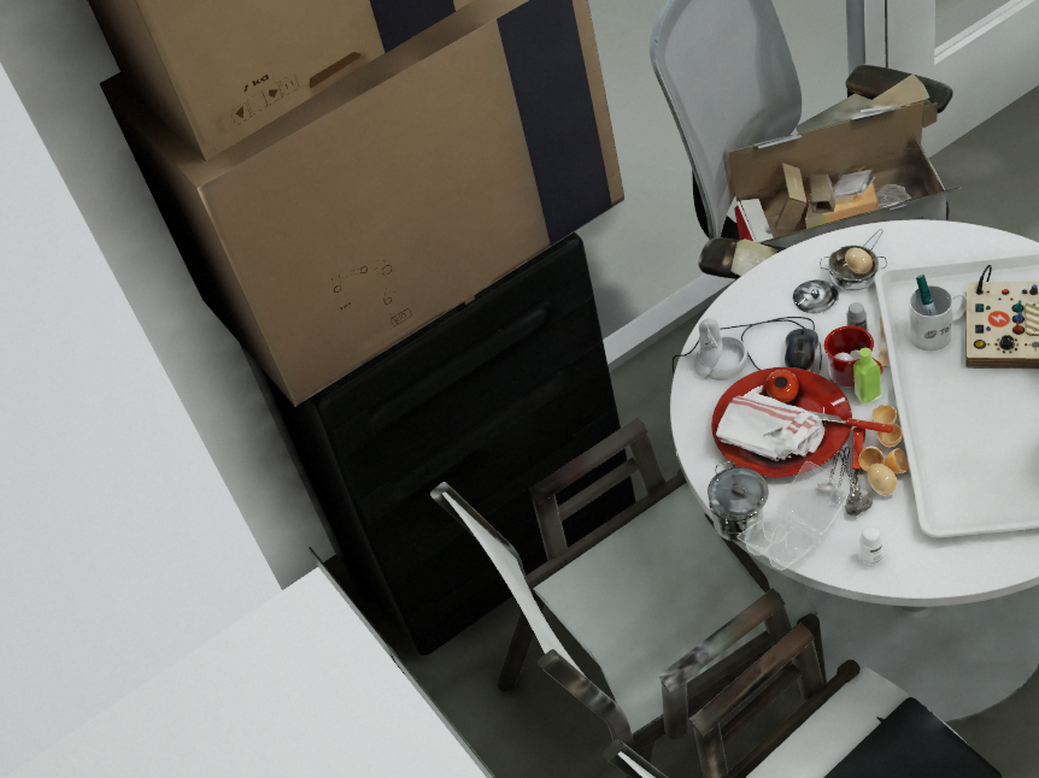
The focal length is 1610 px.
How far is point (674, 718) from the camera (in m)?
2.950
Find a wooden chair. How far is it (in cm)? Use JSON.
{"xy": [802, 747], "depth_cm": 293.9}
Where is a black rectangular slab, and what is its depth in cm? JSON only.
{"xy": [907, 759], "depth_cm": 286.3}
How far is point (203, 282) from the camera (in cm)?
299.2
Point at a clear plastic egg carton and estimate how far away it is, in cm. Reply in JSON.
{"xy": [802, 508], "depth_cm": 285.3}
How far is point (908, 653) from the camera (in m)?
3.453
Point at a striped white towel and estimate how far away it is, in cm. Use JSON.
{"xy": [794, 428], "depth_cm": 287.9}
